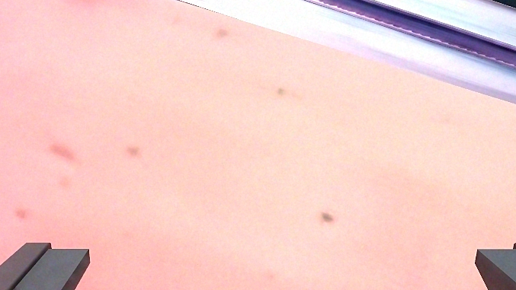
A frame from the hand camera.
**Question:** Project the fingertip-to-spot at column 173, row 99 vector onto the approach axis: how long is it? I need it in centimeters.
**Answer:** 7.0 centimetres

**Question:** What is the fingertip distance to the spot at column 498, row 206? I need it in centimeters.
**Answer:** 11.4 centimetres

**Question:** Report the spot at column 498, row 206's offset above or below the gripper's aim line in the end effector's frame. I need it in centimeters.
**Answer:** Down 1.6 centimetres

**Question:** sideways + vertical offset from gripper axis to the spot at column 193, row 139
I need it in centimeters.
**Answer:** Left 2.4 centimetres and up 1.0 centimetres

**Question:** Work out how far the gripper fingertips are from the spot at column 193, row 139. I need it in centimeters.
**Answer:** 7.1 centimetres

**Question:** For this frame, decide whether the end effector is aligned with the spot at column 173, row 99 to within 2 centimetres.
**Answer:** No

